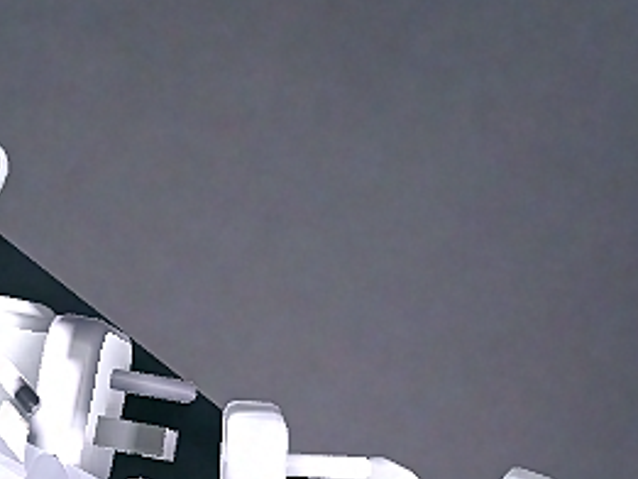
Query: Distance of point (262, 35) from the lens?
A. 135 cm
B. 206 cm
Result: A
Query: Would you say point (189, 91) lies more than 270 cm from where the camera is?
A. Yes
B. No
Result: B
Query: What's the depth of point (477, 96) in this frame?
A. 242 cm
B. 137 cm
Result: B
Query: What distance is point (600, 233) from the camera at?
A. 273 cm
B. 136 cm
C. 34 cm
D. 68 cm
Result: B
